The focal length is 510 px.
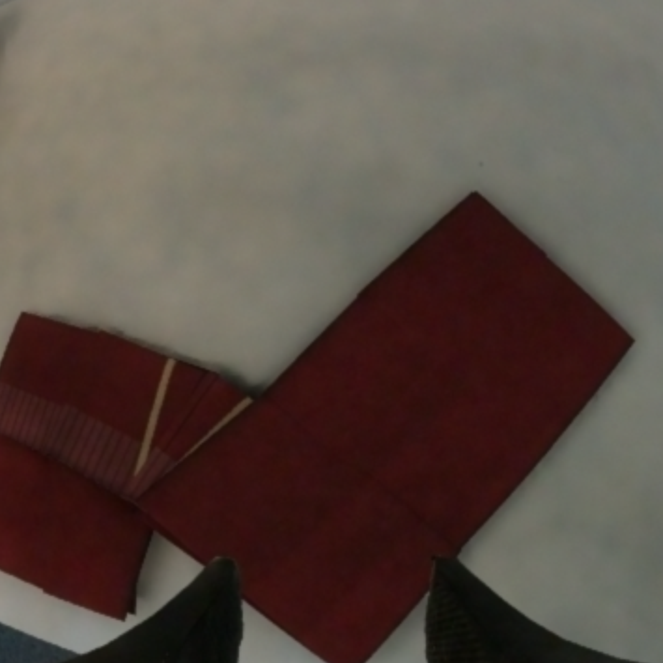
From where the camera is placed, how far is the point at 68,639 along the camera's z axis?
26.5cm

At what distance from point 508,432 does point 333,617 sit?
129 millimetres

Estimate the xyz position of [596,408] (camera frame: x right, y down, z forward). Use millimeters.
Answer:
(143, 36, 249)

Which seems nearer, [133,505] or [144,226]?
[133,505]

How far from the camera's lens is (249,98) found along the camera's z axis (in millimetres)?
319

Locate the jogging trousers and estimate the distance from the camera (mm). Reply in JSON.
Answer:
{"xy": [499, 327], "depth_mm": 256}

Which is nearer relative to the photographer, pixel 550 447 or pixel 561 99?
pixel 550 447

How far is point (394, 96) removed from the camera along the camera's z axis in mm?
303

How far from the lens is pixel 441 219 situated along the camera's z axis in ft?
0.895

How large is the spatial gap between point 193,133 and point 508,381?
24.9cm

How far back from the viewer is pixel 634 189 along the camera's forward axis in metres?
0.270

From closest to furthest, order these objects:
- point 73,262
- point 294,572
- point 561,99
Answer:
1. point 294,572
2. point 561,99
3. point 73,262

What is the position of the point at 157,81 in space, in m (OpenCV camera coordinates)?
(-0.122, -0.189, 0.336)

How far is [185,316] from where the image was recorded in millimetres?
294

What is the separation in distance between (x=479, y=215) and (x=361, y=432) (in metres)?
0.133

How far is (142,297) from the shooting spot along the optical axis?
0.301m

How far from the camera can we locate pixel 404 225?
28.5 centimetres

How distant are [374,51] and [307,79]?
0.049 meters
